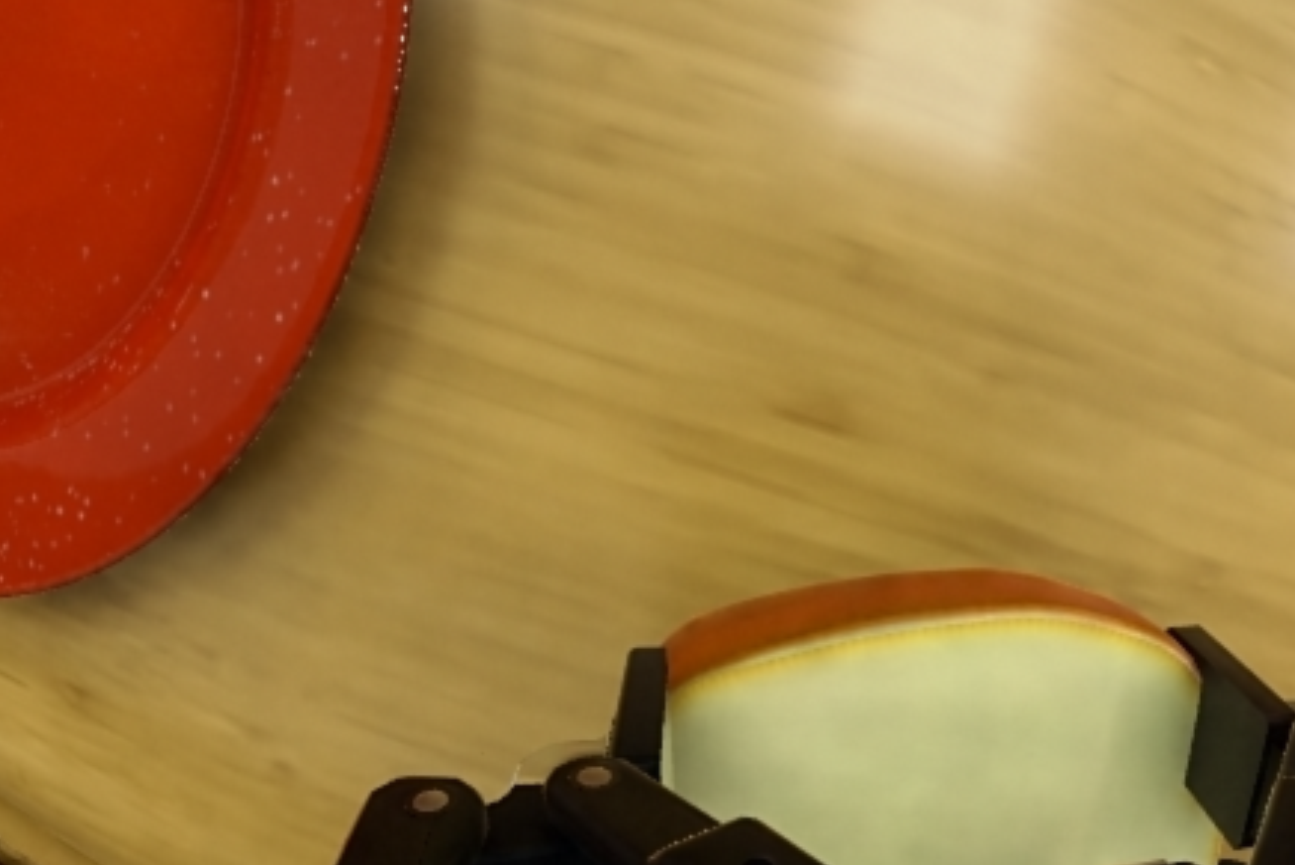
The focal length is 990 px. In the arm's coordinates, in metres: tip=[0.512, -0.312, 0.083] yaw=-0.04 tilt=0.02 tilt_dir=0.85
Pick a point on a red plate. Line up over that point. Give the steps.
Red plate: pixel (4, 164)
Spot straight below the gripper: (872, 570)
Gap right in the image ≈ -0.206 m
Gap up in the image ≈ 0.102 m
Image right, in the arm's axes = (cos(yaw), sin(yaw)) = (cos(-0.04), sin(-0.04)) = (0.999, -0.040)
Image up, in the arm's axes = (-sin(yaw), cos(yaw)) = (0.040, 0.999)
Move = gap right × image right + gap up × image up = -0.206 × (0.999, -0.040) + 0.102 × (0.040, 0.999) = (-0.202, 0.110) m
Target = tip + move = (0.512, -0.312) + (-0.202, 0.110) = (0.310, -0.202) m
Distance to move = √((-0.202)² + 0.110²) = 0.230 m
Lined up already (within 0.02 m)? 0.230 ≥ 0.02, so no
